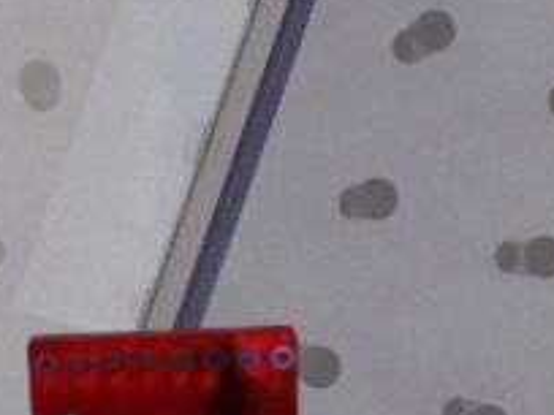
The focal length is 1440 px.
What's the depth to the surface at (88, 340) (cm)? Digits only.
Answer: 10.3
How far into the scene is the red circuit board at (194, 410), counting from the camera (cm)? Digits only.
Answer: 10.5
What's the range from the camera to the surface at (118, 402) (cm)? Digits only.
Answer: 10.4
